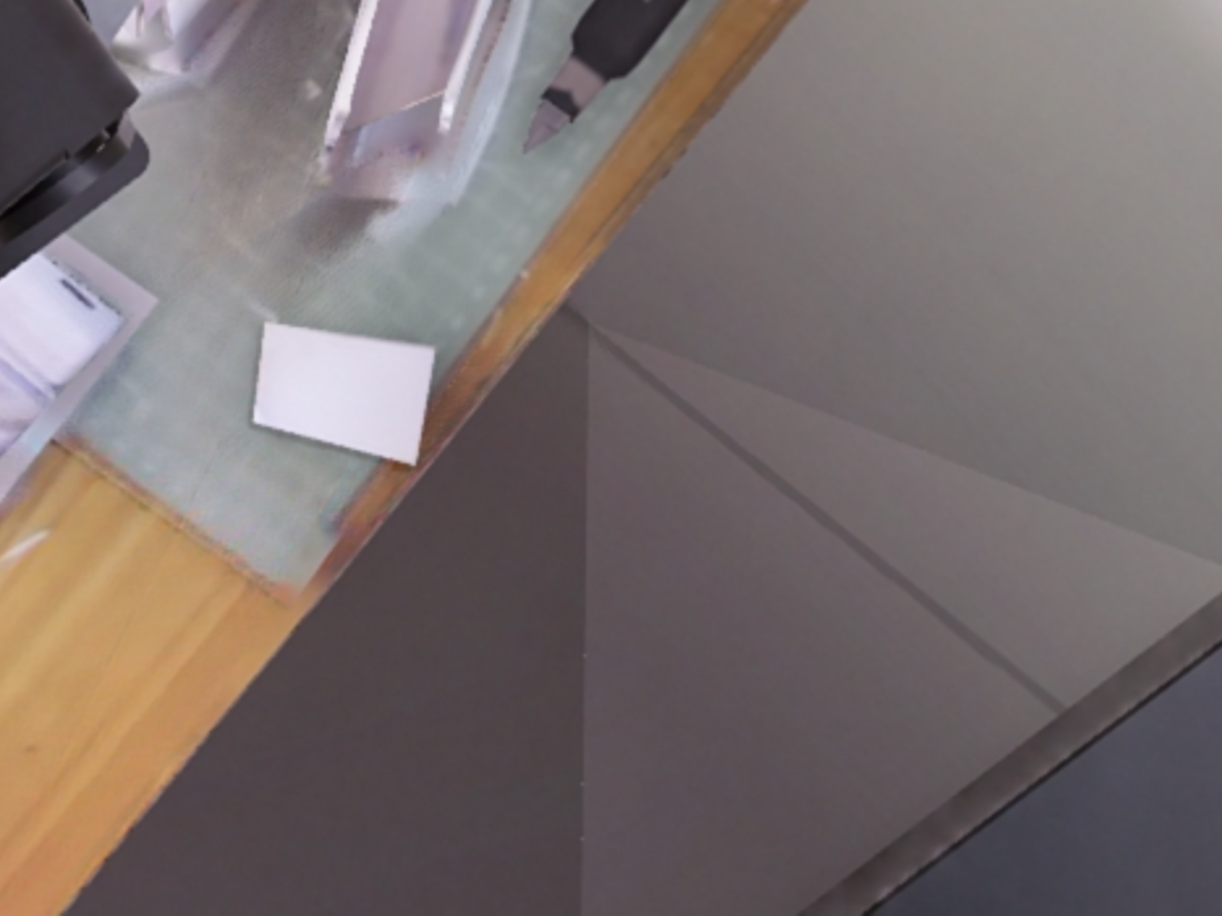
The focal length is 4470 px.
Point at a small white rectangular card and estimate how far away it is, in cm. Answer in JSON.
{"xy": [375, 388], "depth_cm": 125.4}
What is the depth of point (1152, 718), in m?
1.738
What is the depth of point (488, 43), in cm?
127.4
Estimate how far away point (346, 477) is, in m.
1.254
